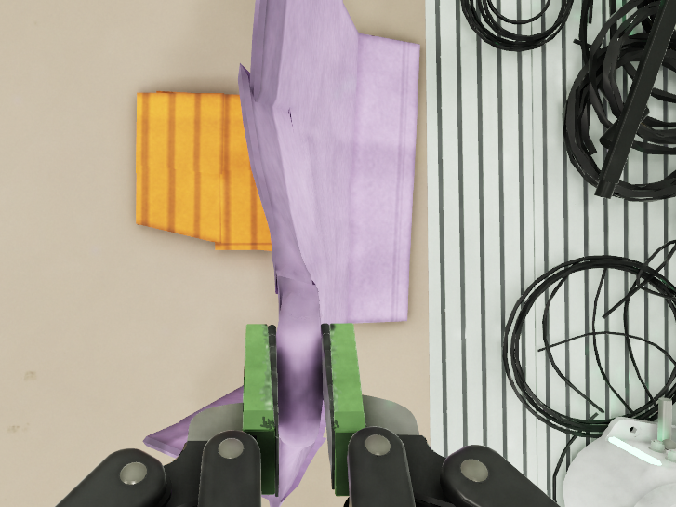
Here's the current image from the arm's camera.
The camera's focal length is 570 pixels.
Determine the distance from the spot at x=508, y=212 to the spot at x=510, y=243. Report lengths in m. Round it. 0.04 m.
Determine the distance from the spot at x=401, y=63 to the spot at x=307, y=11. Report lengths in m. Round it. 0.34 m.
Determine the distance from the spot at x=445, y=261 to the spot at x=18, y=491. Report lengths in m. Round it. 0.54 m.
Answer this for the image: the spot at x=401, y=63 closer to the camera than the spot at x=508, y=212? Yes.
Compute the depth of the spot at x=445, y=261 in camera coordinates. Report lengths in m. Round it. 0.73 m.
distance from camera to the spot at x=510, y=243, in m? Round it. 0.74 m.
